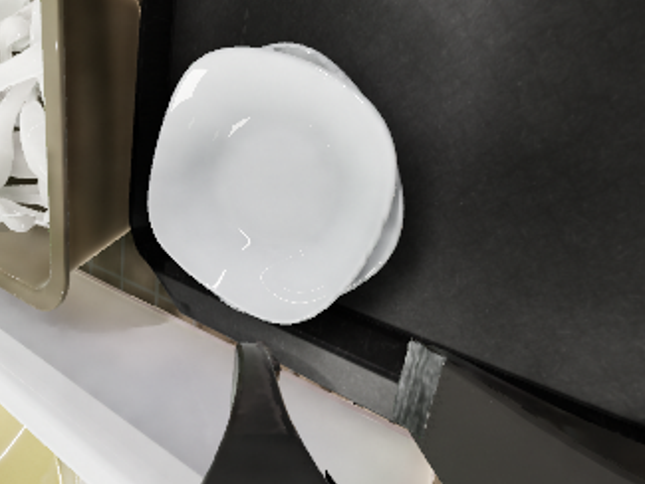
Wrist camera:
**Question:** From the camera's point of view, which is nearer: point (2, 300) or point (501, 8)?
**Answer:** Point (501, 8).

**Question:** quick q: point (165, 300) farther from cam than point (564, 276)?
**Answer:** yes

**Question:** Does point (128, 179) or point (300, 235) sit farther from the camera?
**Answer:** Point (128, 179) is the farther one.

**Question:** Distance of the white bowl at (260, 195) from the lens?
**Answer:** Approximately 242 millimetres.

